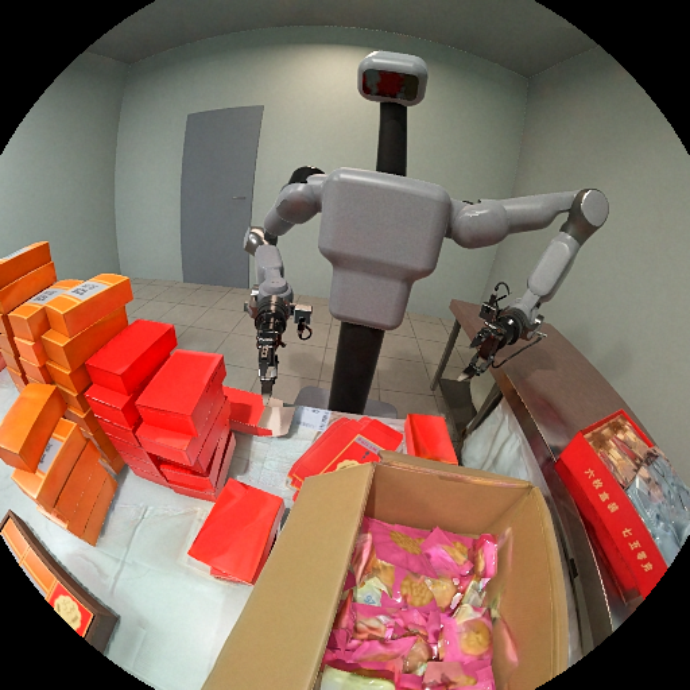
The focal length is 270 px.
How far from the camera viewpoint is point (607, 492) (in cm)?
30.8

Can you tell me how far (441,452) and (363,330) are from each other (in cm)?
36.1

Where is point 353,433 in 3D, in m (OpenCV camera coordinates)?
(0.021, 0.208, 0.615)

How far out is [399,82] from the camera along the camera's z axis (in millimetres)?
354

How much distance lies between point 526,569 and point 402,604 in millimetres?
190

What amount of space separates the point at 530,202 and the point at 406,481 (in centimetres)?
64.0

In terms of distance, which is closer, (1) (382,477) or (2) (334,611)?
(2) (334,611)

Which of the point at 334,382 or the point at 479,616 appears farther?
the point at 334,382

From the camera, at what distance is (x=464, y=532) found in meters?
0.41

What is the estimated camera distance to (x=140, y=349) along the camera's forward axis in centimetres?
34.7

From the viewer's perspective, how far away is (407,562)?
29.8cm

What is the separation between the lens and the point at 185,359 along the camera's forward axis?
416 mm

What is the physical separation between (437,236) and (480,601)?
71.1cm

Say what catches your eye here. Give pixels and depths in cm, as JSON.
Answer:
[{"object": "wrapped cake", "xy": [464, 625], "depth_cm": 20.9}, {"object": "orange box", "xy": [112, 294], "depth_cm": 33.6}, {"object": "red box", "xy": [116, 375], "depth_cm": 29.3}, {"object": "big cardboard box", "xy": [294, 642], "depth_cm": 14.3}]

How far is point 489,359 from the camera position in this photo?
50.4 cm

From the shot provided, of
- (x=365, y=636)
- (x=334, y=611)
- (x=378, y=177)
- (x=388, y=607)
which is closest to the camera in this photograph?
(x=334, y=611)

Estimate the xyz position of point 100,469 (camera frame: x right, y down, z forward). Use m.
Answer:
(-0.458, 0.233, 0.321)

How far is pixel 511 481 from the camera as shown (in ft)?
1.06
